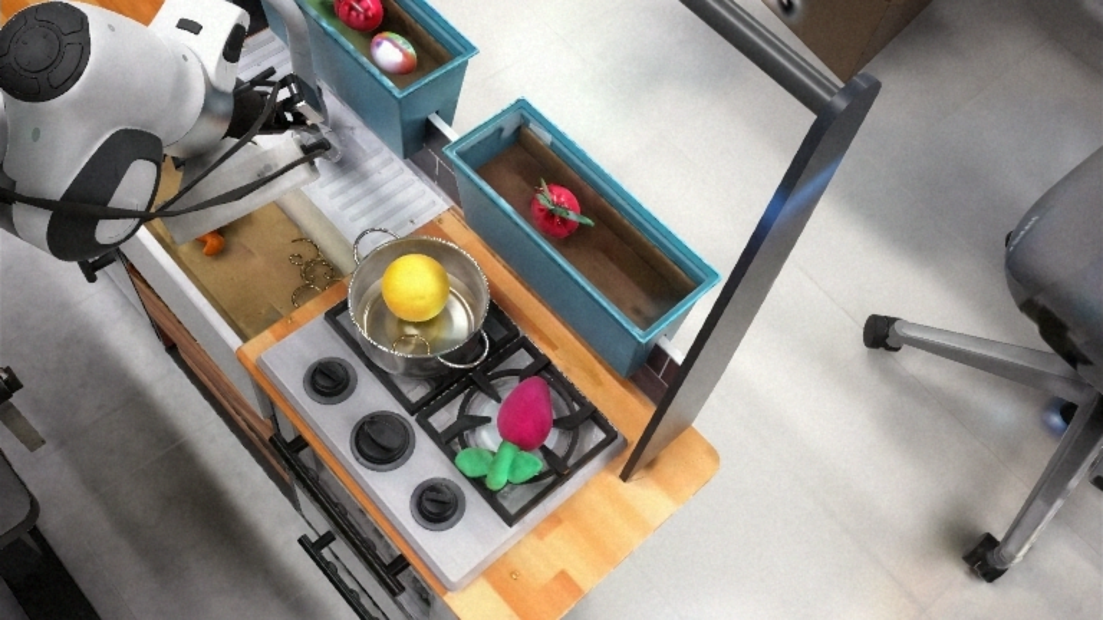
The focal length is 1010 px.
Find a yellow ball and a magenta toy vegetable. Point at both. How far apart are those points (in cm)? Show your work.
Yellow ball: pixel (418, 284), depth ≈ 93.6 cm
Magenta toy vegetable: pixel (526, 412), depth ≈ 90.7 cm
Gap in the image plane ≈ 15.3 cm
Depth gap = 93.6 − 90.7 = 2.9 cm
Straight-line distance = √(gap in the image plane² + depth gap²) = √(15.3² + 2.9²) = 15.6 cm
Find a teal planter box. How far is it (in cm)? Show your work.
Location: (654, 274)
Opposite edges: (471, 129), (676, 331)
Size in pixels = √((676 − 471)² + (331 − 129)²) = 288 px
Actual size ≈ 26.5 cm
Distance = focal length × actual size ÷ size in pixels = 1010 × 26.5 ÷ 288 = 92.9 cm
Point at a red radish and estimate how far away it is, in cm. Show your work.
Location: (565, 211)
Opposite edges: (535, 223), (574, 196)
Size in pixels = √((574 − 535)² + (223 − 196)²) = 47 px
Actual size ≈ 4.3 cm
Distance = focal length × actual size ÷ size in pixels = 1010 × 4.3 ÷ 47 = 92.4 cm
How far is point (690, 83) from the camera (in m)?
2.00
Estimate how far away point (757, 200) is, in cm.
188.1
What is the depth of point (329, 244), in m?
1.13
